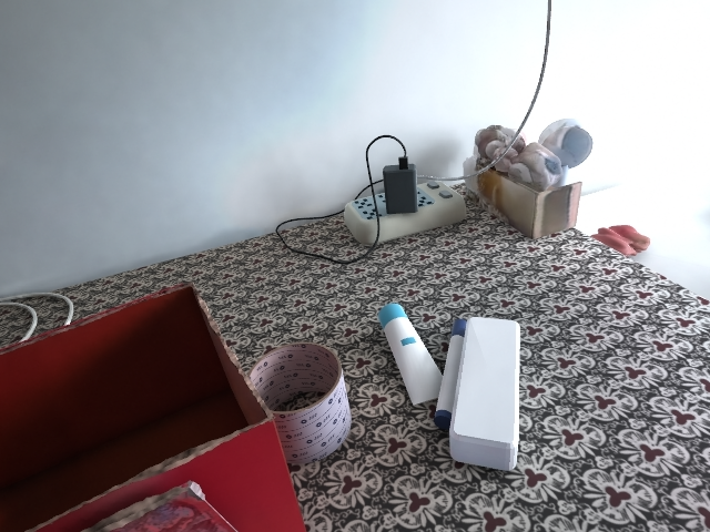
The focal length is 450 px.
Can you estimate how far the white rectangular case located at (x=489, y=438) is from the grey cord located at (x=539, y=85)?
Approx. 41.7 cm.

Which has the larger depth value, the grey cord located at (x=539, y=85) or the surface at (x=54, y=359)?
The grey cord located at (x=539, y=85).

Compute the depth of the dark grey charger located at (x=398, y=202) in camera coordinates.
Approx. 62.7 cm.

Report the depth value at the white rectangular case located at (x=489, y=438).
Approx. 32.1 cm.

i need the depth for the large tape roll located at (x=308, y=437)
Approx. 34.1 cm.

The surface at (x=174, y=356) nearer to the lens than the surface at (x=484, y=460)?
No.

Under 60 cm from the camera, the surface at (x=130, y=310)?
Yes.

